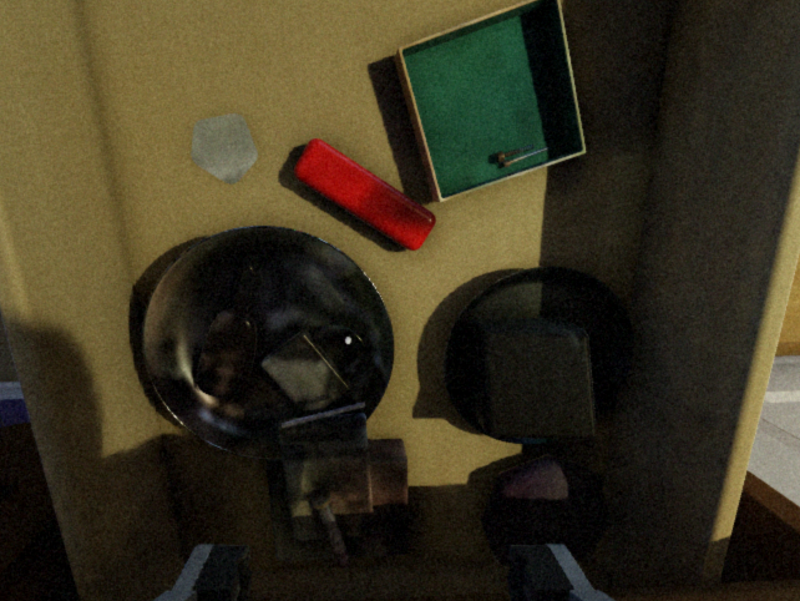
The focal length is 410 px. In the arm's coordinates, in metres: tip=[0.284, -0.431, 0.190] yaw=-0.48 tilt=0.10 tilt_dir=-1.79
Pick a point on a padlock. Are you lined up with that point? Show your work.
Padlock: at (297, 369)
Where the gripper would land: (365, 382)
Offset right in the image: about -0.038 m
Offset up in the image: about 0.010 m
Image right, in the arm's axes = (cos(yaw), sin(yaw)) = (cos(-0.48), sin(-0.48)) = (0.887, -0.462)
Image up, in the arm's axes = (-sin(yaw), cos(yaw)) = (0.462, 0.887)
Move = offset right * image right + offset up * image up = -0.038 * (0.887, -0.462) + 0.010 * (0.462, 0.887) = (-0.029, 0.026) m
New position = tip + move = (0.284, -0.431) + (-0.029, 0.026) = (0.255, -0.405) m
Distance to move = sqrt((-0.029)^2 + 0.026^2) = 0.039 m
Lined up (within 0.02 m)? 0.039 >= 0.02, so no
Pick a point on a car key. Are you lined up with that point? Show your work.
Car key: at (237, 337)
Where the gripper would land: (365, 382)
Offset right in the image: about -0.068 m
Offset up in the image: about 0.030 m
Image right, in the arm's axes = (cos(yaw), sin(yaw)) = (cos(-0.48), sin(-0.48)) = (0.887, -0.462)
Image up, in the arm's axes = (-sin(yaw), cos(yaw)) = (0.462, 0.887)
Move = offset right * image right + offset up * image up = -0.068 * (0.887, -0.462) + 0.030 * (0.462, 0.887) = (-0.046, 0.058) m
New position = tip + move = (0.284, -0.431) + (-0.046, 0.058) = (0.238, -0.373) m
Distance to move = sqrt((-0.046)^2 + 0.058^2) = 0.074 m
Lined up (within 0.02 m)? 0.074 >= 0.02, so no
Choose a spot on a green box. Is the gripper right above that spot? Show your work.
Green box: at (464, 102)
Where the gripper would land: (365, 382)
Offset right in the image: about 0.047 m
Offset up in the image: about 0.146 m
Image right, in the arm's axes = (cos(yaw), sin(yaw)) = (cos(-0.48), sin(-0.48)) = (0.887, -0.462)
Image up, in the arm's axes = (-sin(yaw), cos(yaw)) = (0.462, 0.887)
Move = offset right * image right + offset up * image up = 0.047 * (0.887, -0.462) + 0.146 * (0.462, 0.887) = (0.109, 0.108) m
New position = tip + move = (0.284, -0.431) + (0.109, 0.108) = (0.393, -0.323) m
Distance to move = sqrt(0.109^2 + 0.108^2) = 0.153 m
Lined up (within 0.02 m)? 0.153 >= 0.02, so no
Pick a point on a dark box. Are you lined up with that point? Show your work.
Dark box: at (547, 398)
Where the gripper would land: (365, 382)
Offset right in the image: about 0.089 m
Offset up in the image: about 0.006 m, ignoring height (the point only appears below the landing spot because of the viewpoint)
Image right, in the arm's axes = (cos(yaw), sin(yaw)) = (cos(-0.48), sin(-0.48)) = (0.887, -0.462)
Image up, in the arm's axes = (-sin(yaw), cos(yaw)) = (0.462, 0.887)
Move = offset right * image right + offset up * image up = 0.089 * (0.887, -0.462) + 0.006 * (0.462, 0.887) = (0.082, -0.036) m
New position = tip + move = (0.284, -0.431) + (0.082, -0.036) = (0.366, -0.467) m
Distance to move = sqrt(0.082^2 + (-0.036)^2) = 0.090 m
Lined up (within 0.02 m)? 0.090 >= 0.02, so no
